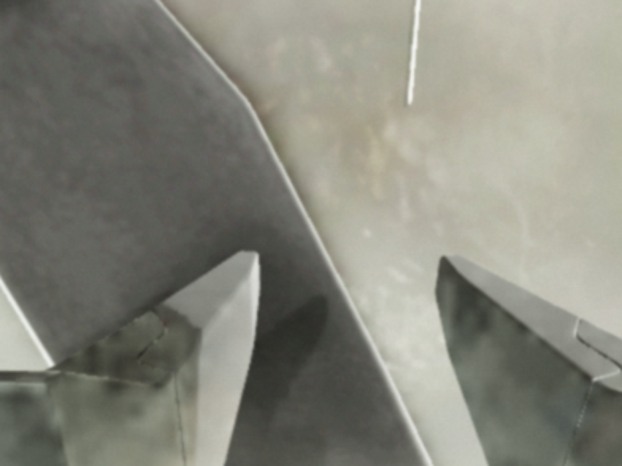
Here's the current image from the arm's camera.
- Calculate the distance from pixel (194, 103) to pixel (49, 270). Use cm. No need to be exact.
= 6
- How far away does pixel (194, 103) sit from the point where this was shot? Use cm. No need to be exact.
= 12
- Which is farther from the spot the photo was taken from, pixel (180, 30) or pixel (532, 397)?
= pixel (180, 30)
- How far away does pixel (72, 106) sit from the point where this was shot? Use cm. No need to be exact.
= 12
